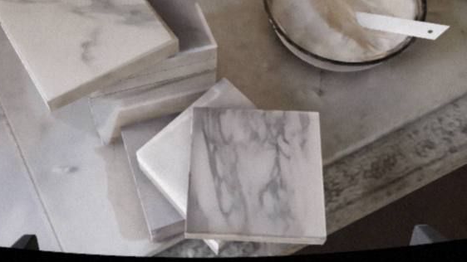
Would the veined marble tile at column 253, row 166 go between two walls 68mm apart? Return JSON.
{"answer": false}
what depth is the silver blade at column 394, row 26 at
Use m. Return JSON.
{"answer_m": 0.551}
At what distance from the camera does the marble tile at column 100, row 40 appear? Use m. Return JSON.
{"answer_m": 0.430}
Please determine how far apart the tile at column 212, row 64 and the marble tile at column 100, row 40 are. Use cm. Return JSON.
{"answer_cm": 9.0}
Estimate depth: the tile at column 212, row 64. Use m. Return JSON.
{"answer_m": 0.464}
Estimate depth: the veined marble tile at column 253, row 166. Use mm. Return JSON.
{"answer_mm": 442}
